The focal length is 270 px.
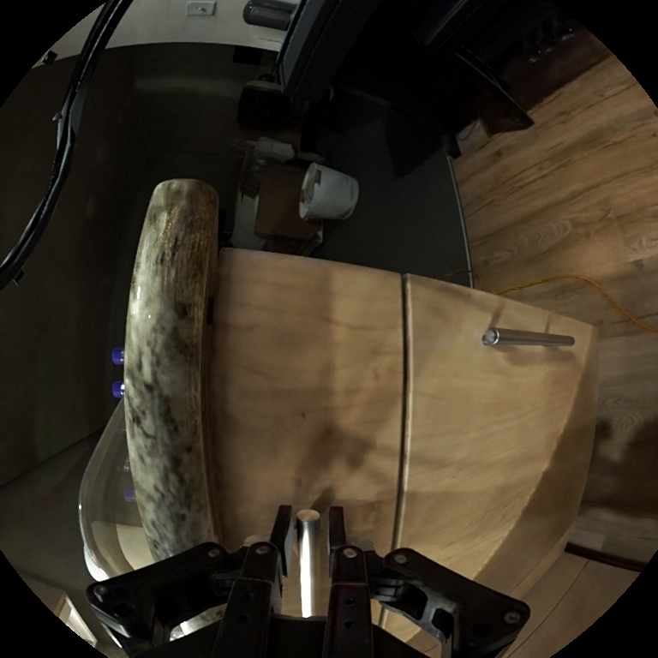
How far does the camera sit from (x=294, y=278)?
150 millimetres

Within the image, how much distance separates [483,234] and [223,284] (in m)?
0.981

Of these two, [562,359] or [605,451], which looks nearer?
[562,359]

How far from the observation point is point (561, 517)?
29.4cm

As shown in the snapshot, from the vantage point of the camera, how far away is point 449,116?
2.991 feet

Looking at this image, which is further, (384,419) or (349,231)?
(349,231)

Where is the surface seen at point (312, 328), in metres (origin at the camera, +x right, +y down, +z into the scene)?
(-0.009, 0.000, 0.151)

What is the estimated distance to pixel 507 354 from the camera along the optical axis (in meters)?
0.220

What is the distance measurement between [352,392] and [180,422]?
9.6cm

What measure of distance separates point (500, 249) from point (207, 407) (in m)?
0.953

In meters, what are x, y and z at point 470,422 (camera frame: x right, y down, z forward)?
(0.115, 0.076, 0.192)

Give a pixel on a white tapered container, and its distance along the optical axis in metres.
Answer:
[321,194], 1.677 metres

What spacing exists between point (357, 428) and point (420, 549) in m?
0.134

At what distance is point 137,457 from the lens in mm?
87

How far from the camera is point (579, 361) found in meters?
0.319

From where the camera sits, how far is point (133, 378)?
0.091 m

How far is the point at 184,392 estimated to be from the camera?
0.328 feet

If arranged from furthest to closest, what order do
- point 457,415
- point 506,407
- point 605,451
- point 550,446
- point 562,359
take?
point 605,451 > point 562,359 > point 550,446 > point 506,407 > point 457,415
